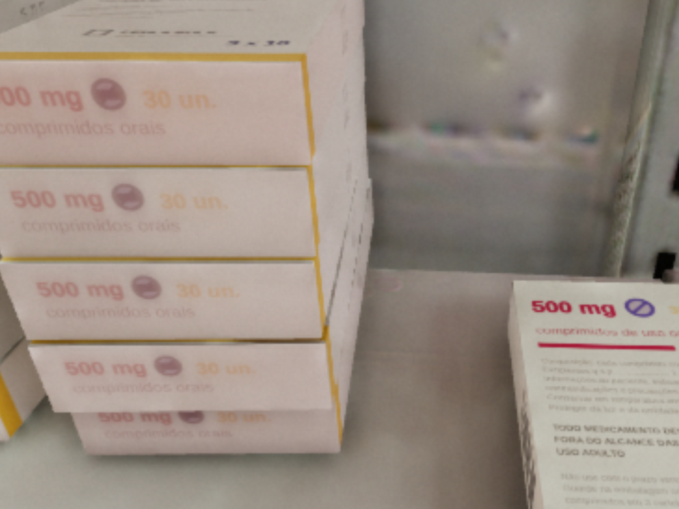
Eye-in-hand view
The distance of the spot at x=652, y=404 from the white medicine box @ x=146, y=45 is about 0.15 m.
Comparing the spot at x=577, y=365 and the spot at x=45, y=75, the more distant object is the spot at x=577, y=365.
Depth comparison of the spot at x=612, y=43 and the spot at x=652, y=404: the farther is the spot at x=612, y=43.
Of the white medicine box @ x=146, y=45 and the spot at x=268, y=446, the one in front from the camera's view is the white medicine box @ x=146, y=45.
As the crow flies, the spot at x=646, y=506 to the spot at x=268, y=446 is 0.10 m.
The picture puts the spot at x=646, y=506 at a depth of 0.13 m.
